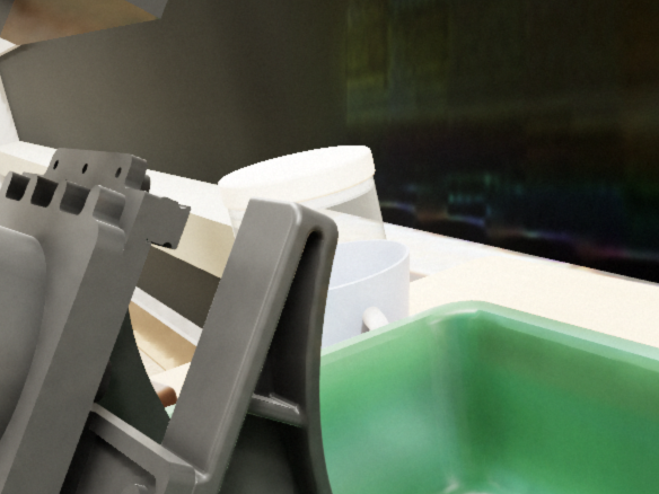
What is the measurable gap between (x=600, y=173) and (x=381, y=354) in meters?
0.50

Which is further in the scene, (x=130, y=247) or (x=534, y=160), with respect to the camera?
(x=534, y=160)

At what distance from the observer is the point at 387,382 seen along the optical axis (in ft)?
1.21

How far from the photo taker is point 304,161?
55.2cm

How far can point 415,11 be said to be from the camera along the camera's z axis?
100.7cm

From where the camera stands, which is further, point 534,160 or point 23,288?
point 534,160

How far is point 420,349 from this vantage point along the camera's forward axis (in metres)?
0.38

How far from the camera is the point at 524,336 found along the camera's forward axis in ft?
1.14

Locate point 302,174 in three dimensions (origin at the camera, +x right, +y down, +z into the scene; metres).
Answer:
(-0.013, -0.037, 0.513)

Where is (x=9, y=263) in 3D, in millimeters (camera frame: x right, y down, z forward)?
(-62, 3, 202)

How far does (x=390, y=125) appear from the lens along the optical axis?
112.9cm

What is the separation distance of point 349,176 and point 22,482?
349 mm

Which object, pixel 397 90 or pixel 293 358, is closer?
pixel 293 358

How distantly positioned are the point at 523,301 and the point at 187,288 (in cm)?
170.3

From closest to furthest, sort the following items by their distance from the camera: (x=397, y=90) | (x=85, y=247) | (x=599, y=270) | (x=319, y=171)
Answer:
(x=85, y=247) < (x=319, y=171) < (x=599, y=270) < (x=397, y=90)

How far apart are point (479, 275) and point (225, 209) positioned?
3.118ft

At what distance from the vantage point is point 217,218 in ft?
4.88

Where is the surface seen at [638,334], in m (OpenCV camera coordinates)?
(0.148, 0.042, 0.480)

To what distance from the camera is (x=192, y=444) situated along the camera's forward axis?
18.6 cm

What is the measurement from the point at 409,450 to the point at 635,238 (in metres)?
0.49

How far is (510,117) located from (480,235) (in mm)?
154

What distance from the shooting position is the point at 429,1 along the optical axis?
0.98 meters

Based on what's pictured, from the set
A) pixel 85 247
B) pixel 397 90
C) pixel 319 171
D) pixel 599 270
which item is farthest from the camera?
pixel 397 90
